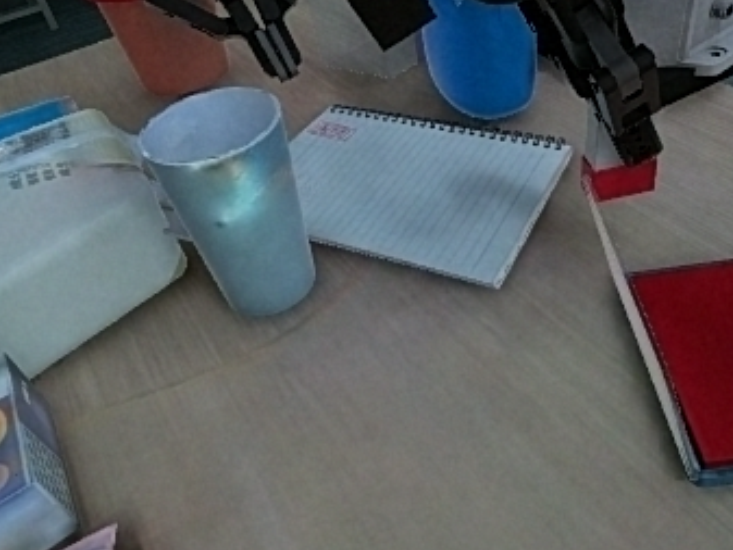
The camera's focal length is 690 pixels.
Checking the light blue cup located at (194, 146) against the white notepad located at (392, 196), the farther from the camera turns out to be the white notepad.
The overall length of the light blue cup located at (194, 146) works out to 0.131 metres.
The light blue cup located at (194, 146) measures 0.065 metres across.
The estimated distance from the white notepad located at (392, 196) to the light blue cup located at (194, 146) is 0.135 metres.
